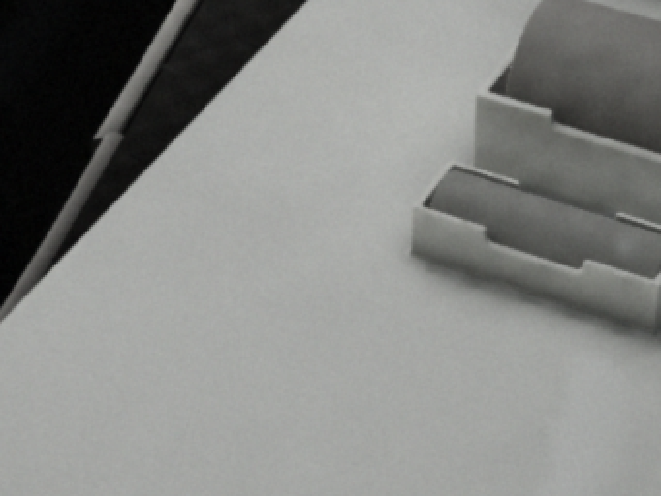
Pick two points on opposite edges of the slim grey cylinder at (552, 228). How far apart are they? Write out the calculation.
Real size ≈ 1.2 cm
Edge pixels: (543, 259), (560, 203)
Size in the image = √((560 - 543)² + (259 - 203)²) = 59 px
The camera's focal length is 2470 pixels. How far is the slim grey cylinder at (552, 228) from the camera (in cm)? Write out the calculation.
Depth = focal length · real size / size in the image = 2470 · 1.2 / 59 = 50.2 cm
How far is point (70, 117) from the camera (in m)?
0.787
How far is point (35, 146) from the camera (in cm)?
76.1
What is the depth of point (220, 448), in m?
0.461
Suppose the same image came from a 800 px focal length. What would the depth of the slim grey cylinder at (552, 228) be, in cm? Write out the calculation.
Depth = focal length · real size / size in the image = 800 · 1.2 / 59 = 16.3 cm
